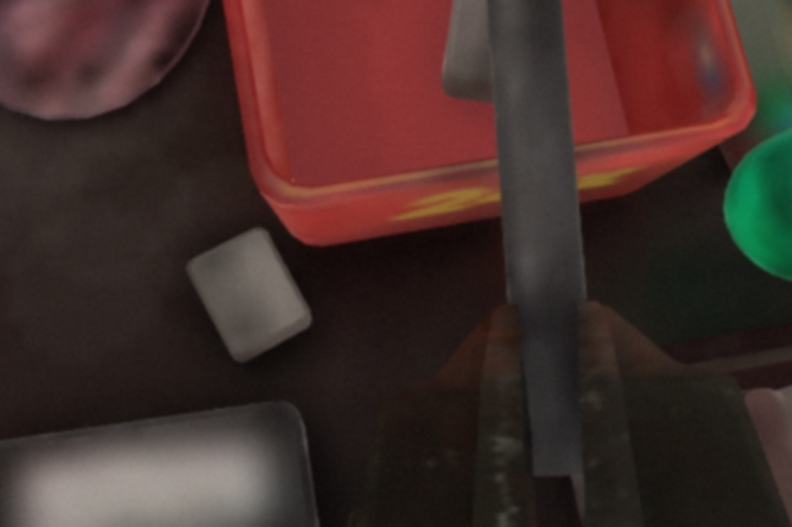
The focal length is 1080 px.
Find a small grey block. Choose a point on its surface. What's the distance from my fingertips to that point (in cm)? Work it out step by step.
Where the fingertips would meet: pixel (547, 317), depth ~ 14.1 cm
Small grey block: pixel (276, 309), depth ~ 21.4 cm
Forward = object depth - fingertip depth = 21.4 - 14.1 = 7.3 cm
Right of the fingertips ~ -4.7 cm
Down from the fingertips ~ 0.5 cm
Straight-line distance = sqrt(forward**2 + right**2 + down**2) = sqrt(7.3**2 + (-4.7)**2 + 0.5**2) = 8.7 cm
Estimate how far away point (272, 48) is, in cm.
23.4
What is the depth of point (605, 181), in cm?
20.9
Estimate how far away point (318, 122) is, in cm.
23.1
